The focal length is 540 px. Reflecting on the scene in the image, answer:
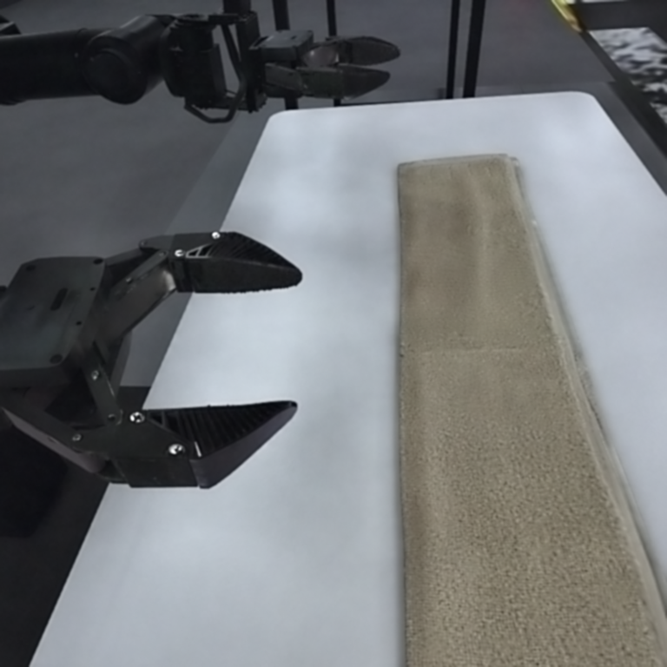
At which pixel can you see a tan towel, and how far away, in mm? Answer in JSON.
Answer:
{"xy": [489, 303], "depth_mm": 567}

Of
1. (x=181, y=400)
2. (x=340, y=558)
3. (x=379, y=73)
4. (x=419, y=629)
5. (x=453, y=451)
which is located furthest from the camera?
(x=379, y=73)

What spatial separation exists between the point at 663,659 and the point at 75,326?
1.231ft

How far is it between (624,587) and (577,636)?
4.7cm

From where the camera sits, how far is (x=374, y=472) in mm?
441

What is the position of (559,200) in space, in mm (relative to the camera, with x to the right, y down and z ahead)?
(299, -176, 717)

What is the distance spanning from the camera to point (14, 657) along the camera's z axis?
31.60 inches

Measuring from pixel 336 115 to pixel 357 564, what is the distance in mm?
845

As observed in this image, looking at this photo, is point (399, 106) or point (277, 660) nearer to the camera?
point (277, 660)

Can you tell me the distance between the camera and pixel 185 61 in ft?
2.08

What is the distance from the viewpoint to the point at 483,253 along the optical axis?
631mm

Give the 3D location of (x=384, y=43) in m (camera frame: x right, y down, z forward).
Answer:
(0.060, -0.343, 0.643)

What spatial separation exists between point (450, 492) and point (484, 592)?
0.245 ft

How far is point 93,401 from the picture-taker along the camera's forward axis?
0.28 meters

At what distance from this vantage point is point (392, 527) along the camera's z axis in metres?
0.40

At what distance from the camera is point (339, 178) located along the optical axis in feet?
2.70

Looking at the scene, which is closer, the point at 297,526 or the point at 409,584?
the point at 409,584

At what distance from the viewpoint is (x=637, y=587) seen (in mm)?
347
